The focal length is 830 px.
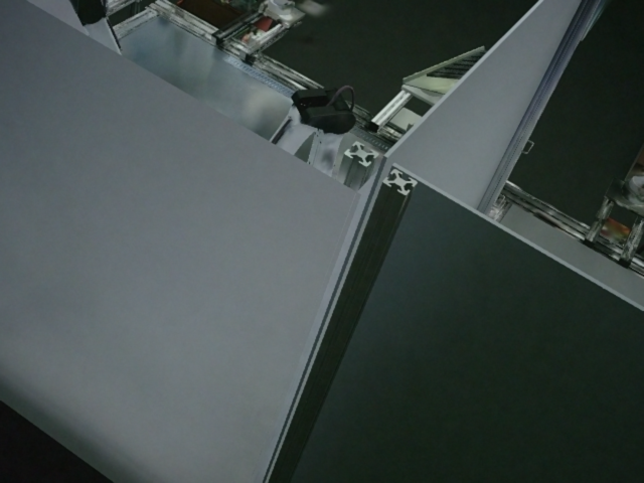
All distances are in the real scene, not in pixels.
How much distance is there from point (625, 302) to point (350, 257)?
33.9 centimetres

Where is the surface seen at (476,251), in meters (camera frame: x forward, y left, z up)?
(0.920, -0.172, -0.011)

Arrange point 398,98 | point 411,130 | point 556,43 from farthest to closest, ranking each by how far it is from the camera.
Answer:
point 398,98
point 556,43
point 411,130

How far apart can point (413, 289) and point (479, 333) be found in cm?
9.5

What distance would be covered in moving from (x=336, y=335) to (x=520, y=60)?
623 mm

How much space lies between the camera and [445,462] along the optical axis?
115.5cm

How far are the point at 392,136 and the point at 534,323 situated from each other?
63.78 inches

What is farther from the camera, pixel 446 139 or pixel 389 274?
pixel 446 139

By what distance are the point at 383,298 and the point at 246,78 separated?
1.62 meters

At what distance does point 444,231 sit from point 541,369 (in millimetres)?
203

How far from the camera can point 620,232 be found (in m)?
2.44

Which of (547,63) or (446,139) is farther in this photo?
(547,63)

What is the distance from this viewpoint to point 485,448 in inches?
43.07

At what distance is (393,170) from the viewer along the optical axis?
911mm

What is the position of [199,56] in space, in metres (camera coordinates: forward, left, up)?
(2.552, 0.377, 0.569)

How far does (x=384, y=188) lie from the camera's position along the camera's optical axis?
0.90m

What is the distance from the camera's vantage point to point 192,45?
258.3 centimetres

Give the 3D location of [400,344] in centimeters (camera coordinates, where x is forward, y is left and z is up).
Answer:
(107.0, -10.2, -13.3)

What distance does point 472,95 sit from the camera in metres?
1.18

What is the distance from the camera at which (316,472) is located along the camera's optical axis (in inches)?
53.03

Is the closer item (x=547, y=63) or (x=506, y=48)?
(x=506, y=48)

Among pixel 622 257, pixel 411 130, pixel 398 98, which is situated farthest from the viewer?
pixel 398 98

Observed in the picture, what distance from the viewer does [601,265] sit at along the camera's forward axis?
2299 mm
